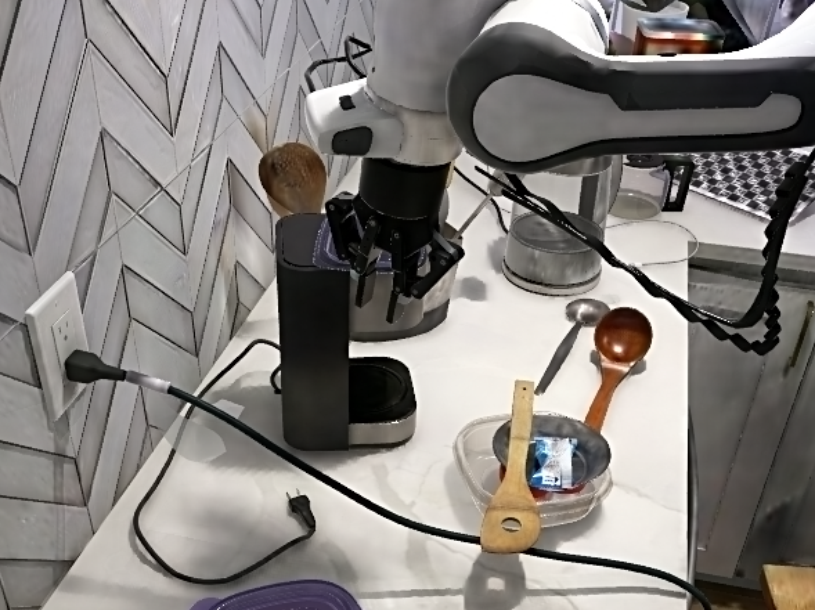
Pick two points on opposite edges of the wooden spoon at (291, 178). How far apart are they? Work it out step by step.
Physical size ≈ 8.5 cm
Edges: (258, 178), (326, 178)
Size in the image = 326 - 258 = 68 px
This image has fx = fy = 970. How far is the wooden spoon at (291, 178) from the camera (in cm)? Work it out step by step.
Distance from the camera = focal length · physical size / size in the image = 970 · 8.5 / 68 = 121.2 cm
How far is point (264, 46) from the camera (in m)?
1.322
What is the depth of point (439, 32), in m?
0.704
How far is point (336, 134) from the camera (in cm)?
75.4
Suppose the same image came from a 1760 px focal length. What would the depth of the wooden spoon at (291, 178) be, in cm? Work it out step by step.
Distance from the camera = focal length · physical size / size in the image = 1760 · 8.5 / 68 = 220.0 cm
